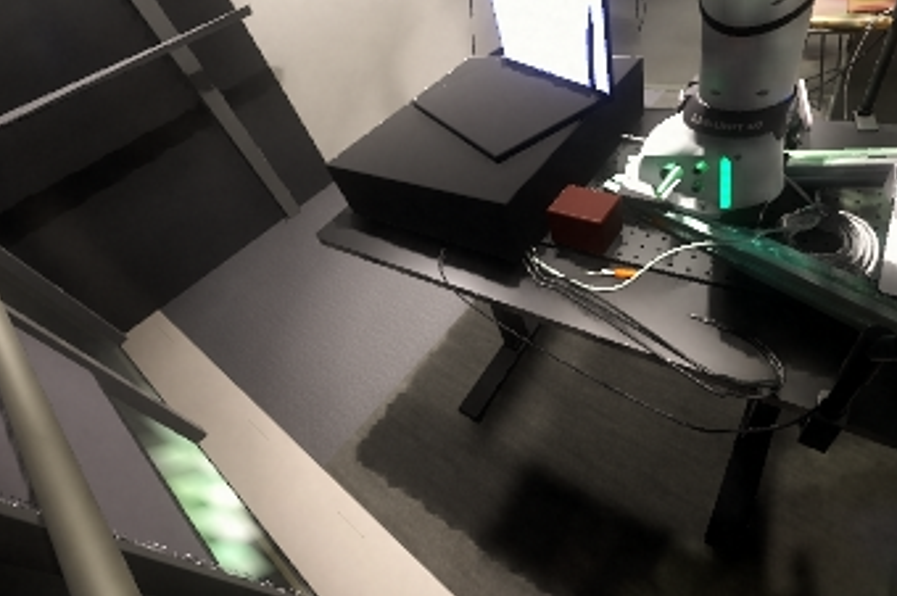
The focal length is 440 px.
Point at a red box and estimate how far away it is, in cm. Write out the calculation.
Position in the image: (600, 212)
Edges: (546, 211), (622, 228)
Size in pixels = √((622 − 546)² + (228 − 211)²) = 78 px
True size ≈ 12.0 cm
Distance from the camera = focal length × true size / size in pixels = 440 × 12.0 / 78 = 67.7 cm
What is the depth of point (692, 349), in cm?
55.3
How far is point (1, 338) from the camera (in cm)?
61.4
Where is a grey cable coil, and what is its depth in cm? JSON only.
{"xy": [837, 222], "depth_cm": 60.7}
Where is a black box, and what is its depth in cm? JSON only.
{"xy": [439, 185], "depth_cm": 69.6}
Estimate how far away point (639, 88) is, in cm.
87.2
